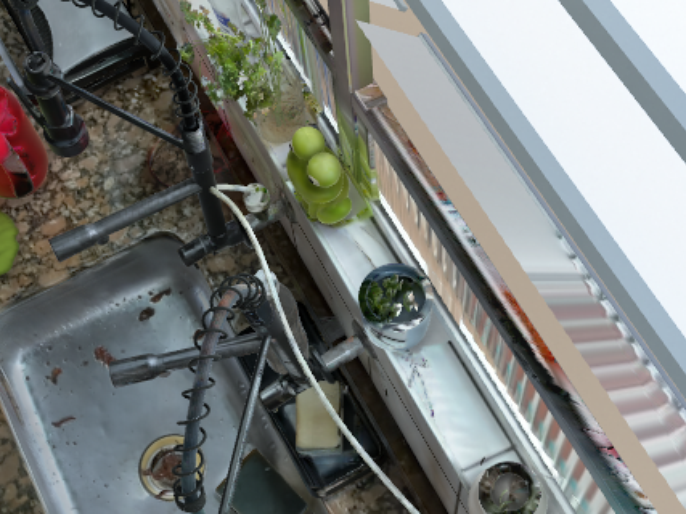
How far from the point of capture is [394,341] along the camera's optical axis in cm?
115.7

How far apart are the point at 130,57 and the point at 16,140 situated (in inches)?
8.49

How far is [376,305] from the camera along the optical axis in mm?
1129

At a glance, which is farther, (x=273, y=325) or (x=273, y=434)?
(x=273, y=434)

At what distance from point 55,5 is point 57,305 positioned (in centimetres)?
43.2

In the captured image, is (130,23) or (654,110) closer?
(654,110)

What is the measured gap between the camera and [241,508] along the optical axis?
1.509 m

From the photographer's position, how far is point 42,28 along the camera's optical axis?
5.344ft

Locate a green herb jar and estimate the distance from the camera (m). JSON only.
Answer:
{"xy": [269, 108], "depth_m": 1.237}

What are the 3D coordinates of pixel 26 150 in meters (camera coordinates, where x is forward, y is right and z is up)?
(1.516, -0.423, 0.143)

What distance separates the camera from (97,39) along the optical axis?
160.3cm

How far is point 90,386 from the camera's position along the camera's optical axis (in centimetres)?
161.3

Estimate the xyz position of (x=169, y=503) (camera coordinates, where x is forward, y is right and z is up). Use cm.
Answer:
(154.2, -23.5, -33.5)

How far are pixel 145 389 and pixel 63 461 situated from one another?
149mm

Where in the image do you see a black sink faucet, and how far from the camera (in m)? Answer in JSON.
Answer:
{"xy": [259, 315], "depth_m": 1.046}

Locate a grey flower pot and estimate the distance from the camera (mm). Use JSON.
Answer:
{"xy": [402, 294], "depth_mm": 1165}

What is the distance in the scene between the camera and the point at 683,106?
0.579 meters

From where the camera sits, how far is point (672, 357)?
717 mm

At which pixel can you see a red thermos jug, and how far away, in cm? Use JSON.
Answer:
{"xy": [0, 138], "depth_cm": 145.2}

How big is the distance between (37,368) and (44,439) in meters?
0.108

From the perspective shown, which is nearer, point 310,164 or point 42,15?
point 310,164
